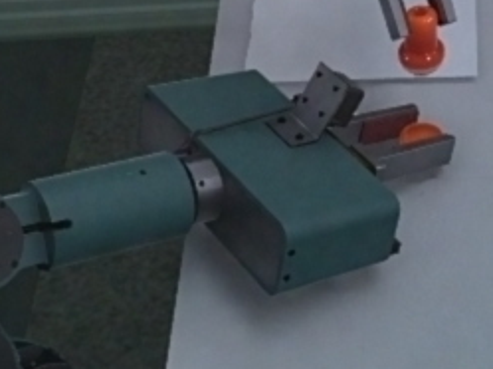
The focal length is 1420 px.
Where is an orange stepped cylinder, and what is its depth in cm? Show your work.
Pixel: (422, 44)
Endpoints: (421, 5), (421, 75)
Apparent size = 75 - 5 = 70 px
Actual size ≈ 3.8 cm
Depth = focal length · actual size / apparent size = 1420 · 3.8 / 70 = 77.1 cm
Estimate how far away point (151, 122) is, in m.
0.81
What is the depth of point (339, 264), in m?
0.74
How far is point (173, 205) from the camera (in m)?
0.74
